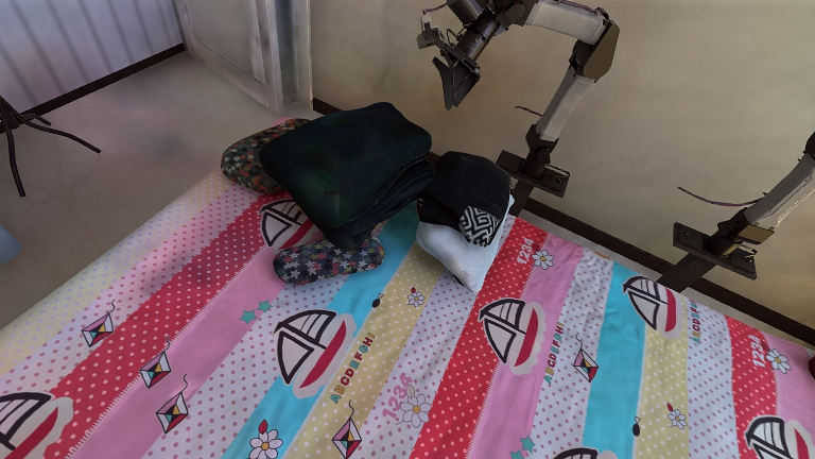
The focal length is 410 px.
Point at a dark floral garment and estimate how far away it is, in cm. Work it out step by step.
Position in the image: (315, 258)
Edge pixels: (275, 270), (383, 248)
Apparent size = √((383 - 275)² + (270 - 248)²) = 110 px
Physical size ≈ 24.8 cm
Depth = focal length × physical size / apparent size = 410 × 24.8 / 110 = 92.4 cm
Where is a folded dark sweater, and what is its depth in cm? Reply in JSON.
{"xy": [363, 152], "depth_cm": 87.1}
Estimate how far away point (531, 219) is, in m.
1.881
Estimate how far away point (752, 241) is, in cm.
105.5
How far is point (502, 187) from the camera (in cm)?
96.8
